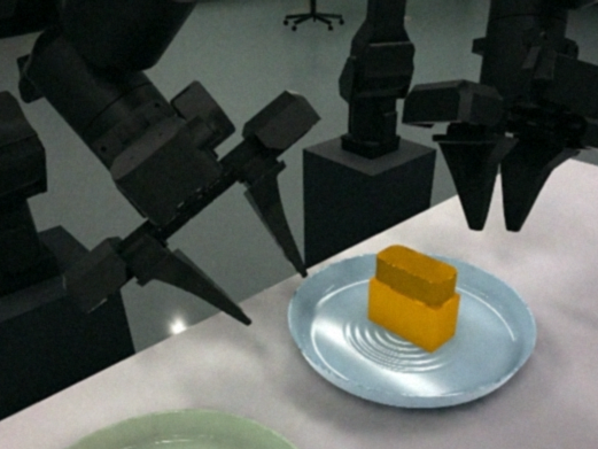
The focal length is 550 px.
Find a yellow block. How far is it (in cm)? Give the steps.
Pixel: (430, 299)
Endpoints: (369, 279), (457, 316)
Size in pixels = √((457 - 369)² + (316 - 279)²) = 95 px
Physical size ≈ 7.0 cm
Distance = focal length × physical size / size in pixels = 550 × 7.0 / 95 = 40.5 cm
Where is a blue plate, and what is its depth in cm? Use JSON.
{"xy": [332, 323], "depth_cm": 44.3}
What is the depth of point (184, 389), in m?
0.392
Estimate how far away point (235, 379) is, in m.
0.400
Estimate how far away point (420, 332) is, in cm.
40.6
